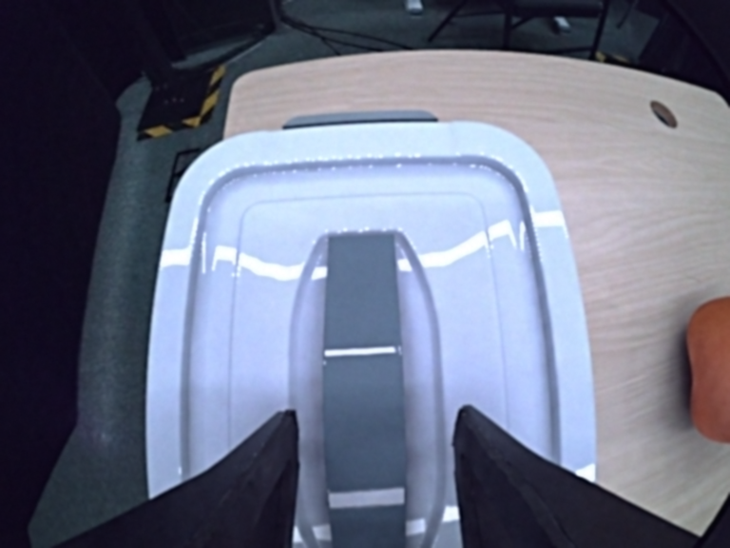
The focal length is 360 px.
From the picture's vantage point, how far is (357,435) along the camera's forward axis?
96 mm

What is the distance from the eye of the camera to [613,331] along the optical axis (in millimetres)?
241

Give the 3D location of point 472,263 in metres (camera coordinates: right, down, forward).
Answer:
(0.040, -0.004, 0.128)

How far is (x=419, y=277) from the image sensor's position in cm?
12.6

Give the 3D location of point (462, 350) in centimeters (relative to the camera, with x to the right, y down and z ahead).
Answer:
(3.3, 2.6, 11.6)

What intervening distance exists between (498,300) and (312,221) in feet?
0.250

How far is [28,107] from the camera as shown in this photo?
23.63 inches

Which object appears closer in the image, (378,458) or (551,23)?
(378,458)

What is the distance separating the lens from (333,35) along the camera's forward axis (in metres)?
1.229

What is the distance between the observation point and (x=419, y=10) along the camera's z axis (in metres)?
1.233

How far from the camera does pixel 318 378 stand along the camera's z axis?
0.384 ft

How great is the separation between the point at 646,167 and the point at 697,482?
0.330 m

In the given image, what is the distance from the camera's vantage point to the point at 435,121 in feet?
0.561

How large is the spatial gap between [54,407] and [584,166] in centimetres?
127.2

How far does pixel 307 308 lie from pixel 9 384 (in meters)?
0.997

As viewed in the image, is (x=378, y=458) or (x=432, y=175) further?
(x=432, y=175)

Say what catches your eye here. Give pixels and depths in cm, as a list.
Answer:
- black chair [538, 9]: 66.2 cm

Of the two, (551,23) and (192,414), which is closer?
(192,414)
